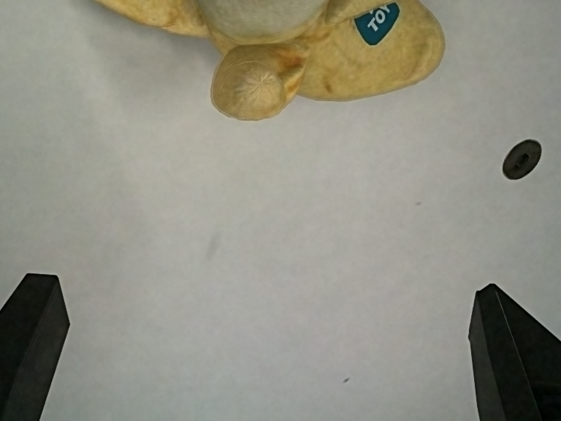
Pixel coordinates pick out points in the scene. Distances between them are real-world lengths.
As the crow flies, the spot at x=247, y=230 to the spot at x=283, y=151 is 0.034 m.
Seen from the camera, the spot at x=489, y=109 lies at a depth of 0.349 m.
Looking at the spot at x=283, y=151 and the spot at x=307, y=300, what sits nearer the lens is the spot at x=283, y=151.
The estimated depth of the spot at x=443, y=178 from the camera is 0.359 m.
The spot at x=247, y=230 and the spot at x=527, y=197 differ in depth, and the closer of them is the spot at x=247, y=230.
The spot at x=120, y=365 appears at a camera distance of 0.341 m.
